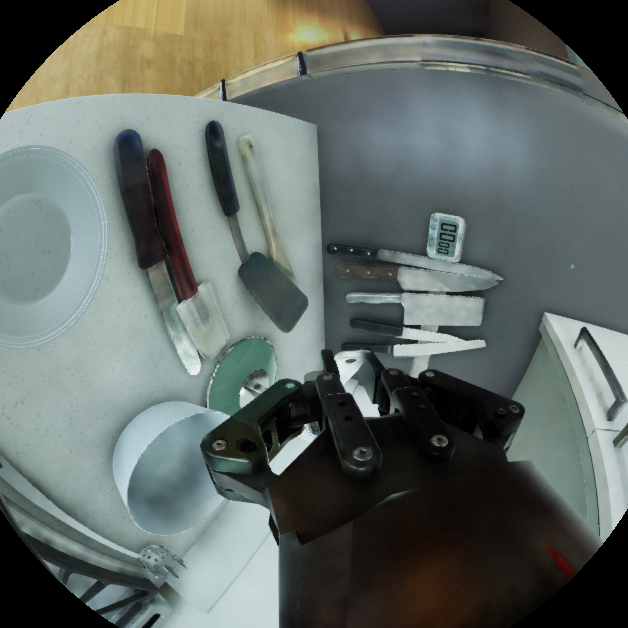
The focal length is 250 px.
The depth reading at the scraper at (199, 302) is 267 mm.
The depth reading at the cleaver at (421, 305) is 486 mm.
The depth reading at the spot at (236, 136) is 265 mm.
